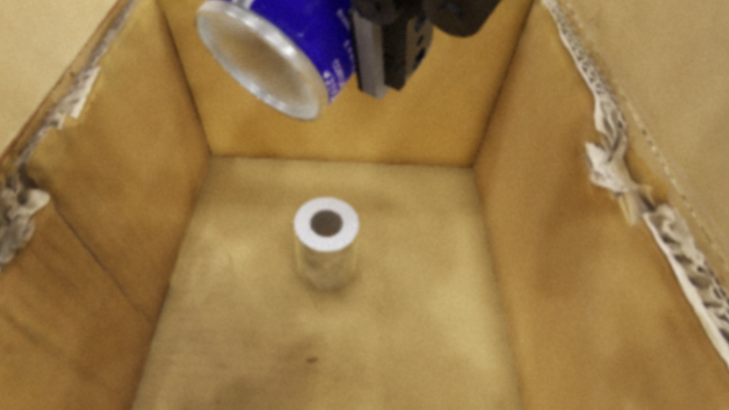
camera distance the surface at 291,245 minus the surface at 113,399: 9 cm
camera-to-hollow cylinder located at 332,239 distance: 26 cm
sensor-to-surface at 687,358 distance: 15 cm
the surface at 257,106 distance from lens: 32 cm
the surface at 200,327 camera distance: 27 cm
Euclidean distance the surface at 95,280 to the hollow cylinder located at 332,239: 12 cm
foreground pick, the surface at 188,87 vs the surface at 95,280: the surface at 95,280
